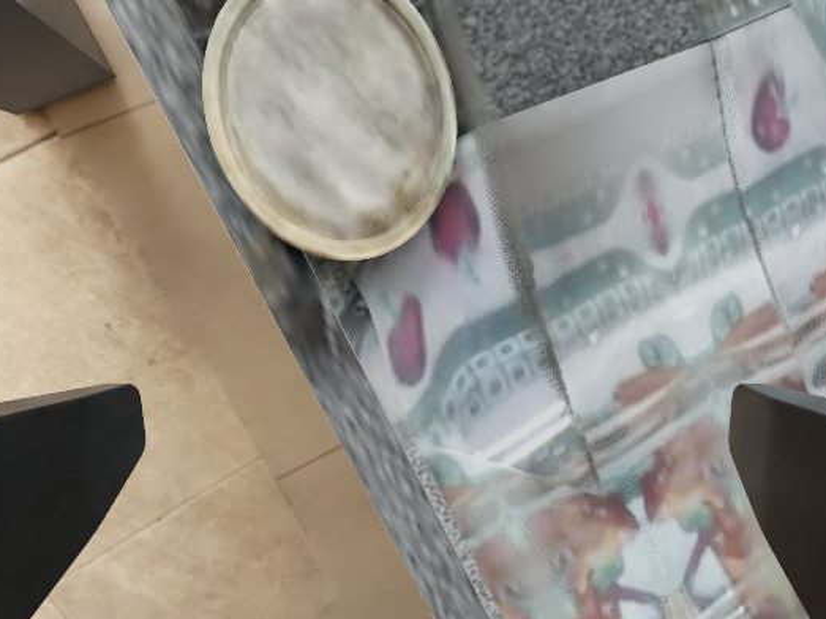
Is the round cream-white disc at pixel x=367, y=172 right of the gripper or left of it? left
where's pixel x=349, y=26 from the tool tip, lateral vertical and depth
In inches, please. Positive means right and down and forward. [-1.7, -3.2, +6.4]
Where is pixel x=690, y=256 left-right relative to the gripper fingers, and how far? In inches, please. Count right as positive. +3.9
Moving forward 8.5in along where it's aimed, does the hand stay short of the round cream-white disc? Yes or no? no
